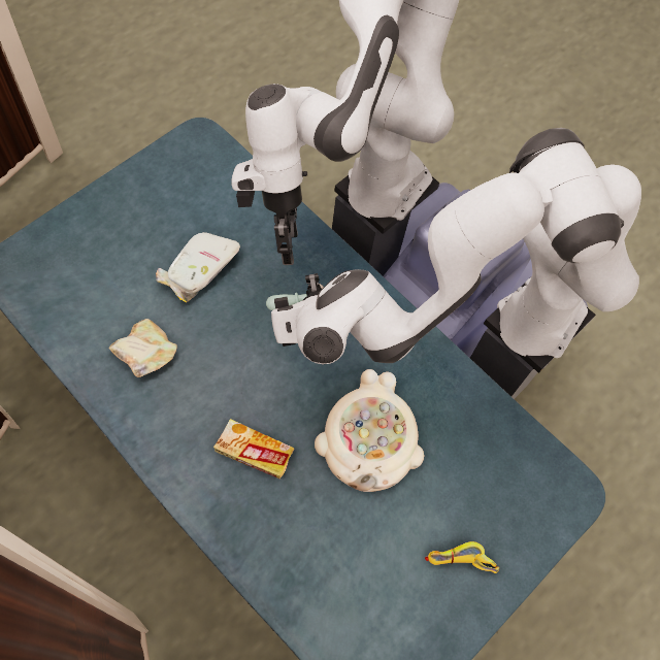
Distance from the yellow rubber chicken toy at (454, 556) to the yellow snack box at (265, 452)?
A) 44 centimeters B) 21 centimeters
A
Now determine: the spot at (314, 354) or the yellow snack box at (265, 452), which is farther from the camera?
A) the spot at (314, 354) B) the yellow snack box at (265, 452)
B
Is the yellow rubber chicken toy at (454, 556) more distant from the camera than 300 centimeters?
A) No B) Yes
A
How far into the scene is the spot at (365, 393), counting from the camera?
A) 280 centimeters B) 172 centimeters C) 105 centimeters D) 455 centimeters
B
